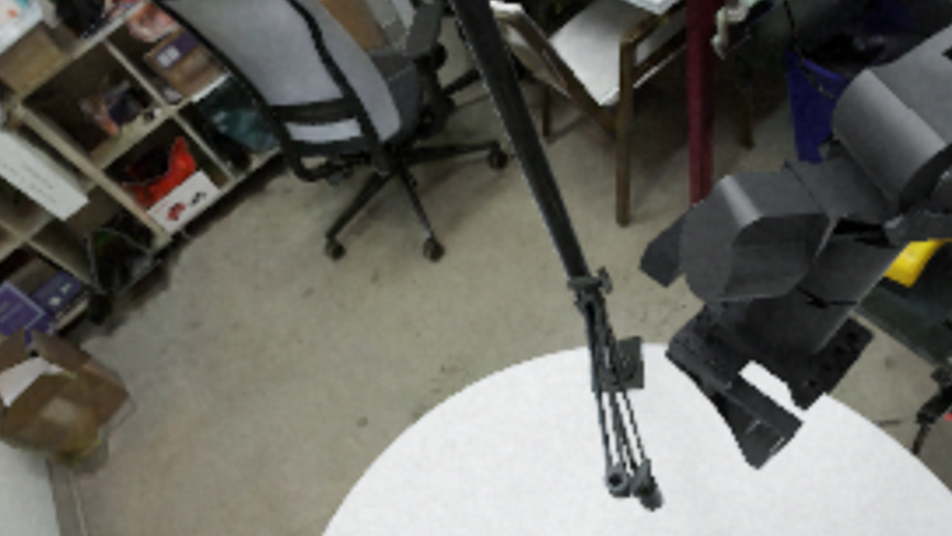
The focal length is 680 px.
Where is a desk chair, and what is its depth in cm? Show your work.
Pixel: (358, 92)
Endpoints: (275, 136), (443, 17)
Size in pixels = √((443 - 275)² + (136 - 17)²) = 206 px
Real size ≈ 60.4 cm
Depth = focal length × real size / size in pixels = 680 × 60.4 / 206 = 199.4 cm
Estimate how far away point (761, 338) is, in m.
0.453
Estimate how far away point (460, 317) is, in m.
2.051
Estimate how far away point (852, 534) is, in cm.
76.3
